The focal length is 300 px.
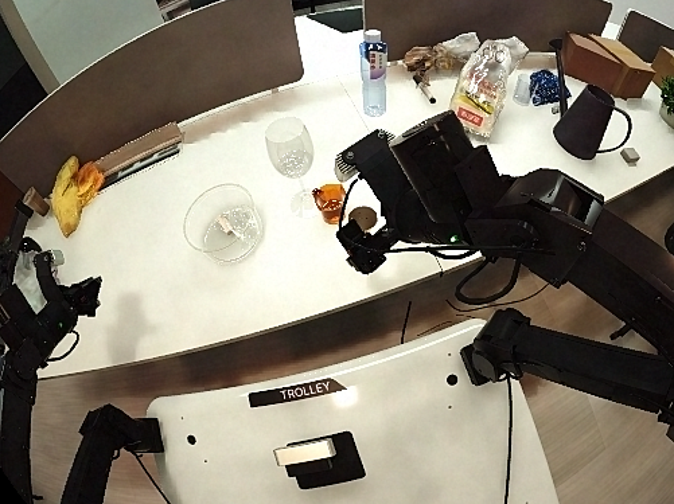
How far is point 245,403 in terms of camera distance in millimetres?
452

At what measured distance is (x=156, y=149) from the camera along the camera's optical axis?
0.79 meters

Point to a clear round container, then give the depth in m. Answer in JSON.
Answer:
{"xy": [207, 208], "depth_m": 0.594}

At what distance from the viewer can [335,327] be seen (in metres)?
1.24

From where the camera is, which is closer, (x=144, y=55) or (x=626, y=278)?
(x=626, y=278)

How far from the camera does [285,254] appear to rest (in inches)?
22.36

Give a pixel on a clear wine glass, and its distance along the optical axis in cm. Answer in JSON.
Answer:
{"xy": [284, 139], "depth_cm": 49.8}

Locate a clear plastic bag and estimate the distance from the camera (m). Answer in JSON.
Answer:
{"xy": [484, 106], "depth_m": 0.589}

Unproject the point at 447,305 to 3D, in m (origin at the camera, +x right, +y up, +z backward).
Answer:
(0.470, -0.237, -1.215)

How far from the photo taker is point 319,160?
2.185ft

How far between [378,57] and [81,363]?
99.3cm

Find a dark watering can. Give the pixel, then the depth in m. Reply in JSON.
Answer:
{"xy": [585, 110], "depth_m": 0.496}

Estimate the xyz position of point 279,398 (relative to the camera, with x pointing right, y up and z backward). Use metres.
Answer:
(-0.099, -0.241, -0.448)

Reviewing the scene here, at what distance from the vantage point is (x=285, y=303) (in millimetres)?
525

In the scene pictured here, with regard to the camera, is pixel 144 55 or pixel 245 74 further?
pixel 245 74

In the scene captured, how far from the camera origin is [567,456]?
2.661ft

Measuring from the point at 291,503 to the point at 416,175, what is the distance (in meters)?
0.51

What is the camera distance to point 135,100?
0.67m

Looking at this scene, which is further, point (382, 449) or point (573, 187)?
point (382, 449)

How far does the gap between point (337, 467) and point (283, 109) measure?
848mm

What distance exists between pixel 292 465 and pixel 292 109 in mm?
812

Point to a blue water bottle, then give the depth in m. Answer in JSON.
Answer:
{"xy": [369, 77], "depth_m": 0.604}
